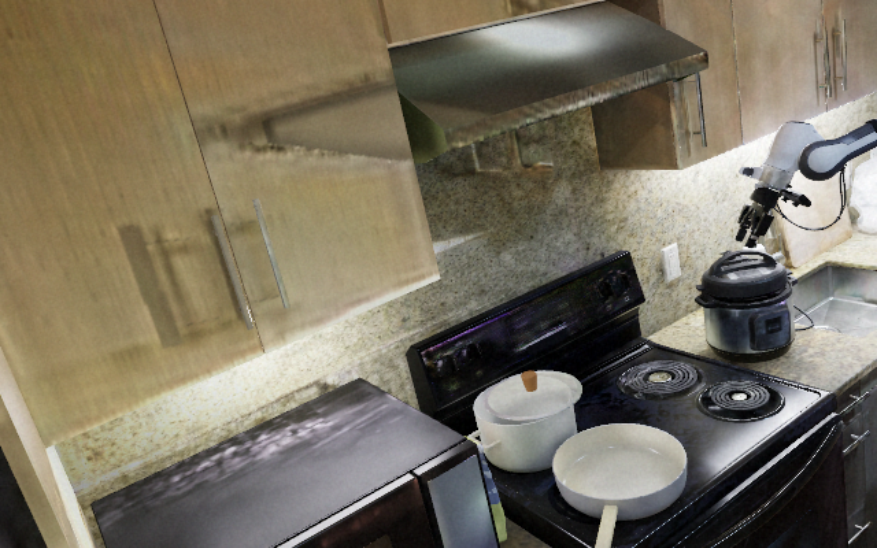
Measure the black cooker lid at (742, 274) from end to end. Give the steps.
Physical size ≈ 23.6 cm
Opposite edges: (703, 274), (791, 274)
Apparent size = 791 − 703 = 88 px
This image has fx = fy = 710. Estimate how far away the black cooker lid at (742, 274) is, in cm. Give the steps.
Depth = focal length × physical size ÷ apparent size = 710 × 23.6 ÷ 88 = 190.4 cm
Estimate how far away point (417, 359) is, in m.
1.73
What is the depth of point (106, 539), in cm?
124.5
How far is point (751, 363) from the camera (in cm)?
199.0
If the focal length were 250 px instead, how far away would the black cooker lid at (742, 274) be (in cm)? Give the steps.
Depth = focal length × physical size ÷ apparent size = 250 × 23.6 ÷ 88 = 67.0 cm
